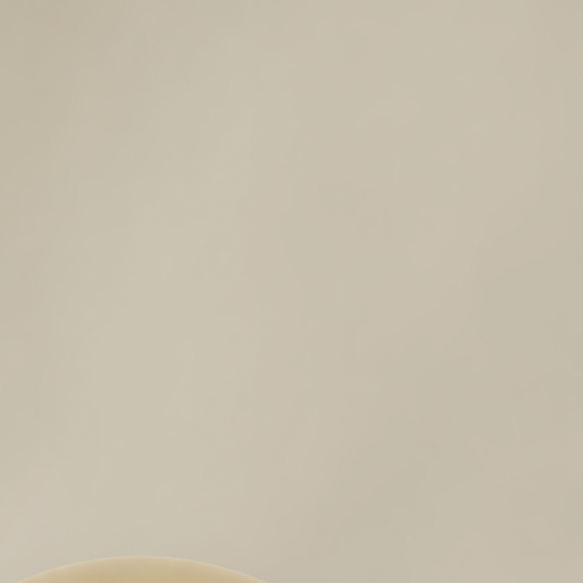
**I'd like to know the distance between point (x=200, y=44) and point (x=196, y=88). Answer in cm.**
0.5 cm

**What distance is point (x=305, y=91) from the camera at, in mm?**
212 mm

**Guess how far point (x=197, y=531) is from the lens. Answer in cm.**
21.9 cm

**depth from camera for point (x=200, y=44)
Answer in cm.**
21.0 cm

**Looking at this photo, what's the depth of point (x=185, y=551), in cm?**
21.9 cm

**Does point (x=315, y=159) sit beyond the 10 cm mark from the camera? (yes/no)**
yes

